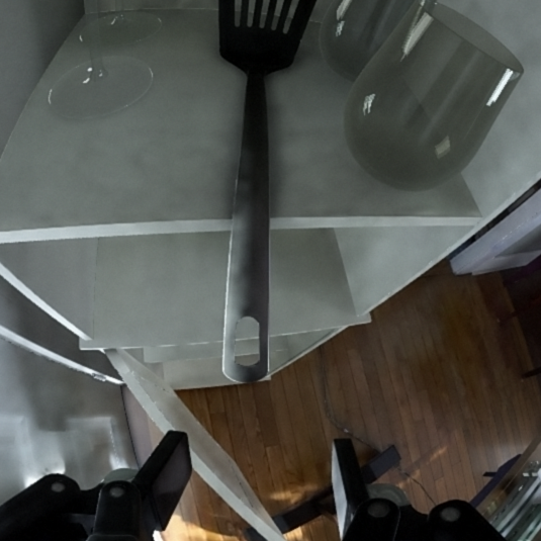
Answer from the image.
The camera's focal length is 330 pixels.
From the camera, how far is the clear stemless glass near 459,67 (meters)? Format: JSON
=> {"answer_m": 0.111}
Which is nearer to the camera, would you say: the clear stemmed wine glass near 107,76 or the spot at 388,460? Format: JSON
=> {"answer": "clear stemmed wine glass near 107,76"}
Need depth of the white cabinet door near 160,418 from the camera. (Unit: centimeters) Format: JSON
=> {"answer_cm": 35.0}
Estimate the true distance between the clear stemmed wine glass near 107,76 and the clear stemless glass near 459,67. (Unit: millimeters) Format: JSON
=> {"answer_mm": 226}
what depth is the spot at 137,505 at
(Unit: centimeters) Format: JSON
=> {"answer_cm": 7.0}
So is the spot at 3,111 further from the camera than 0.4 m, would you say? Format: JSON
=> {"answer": false}
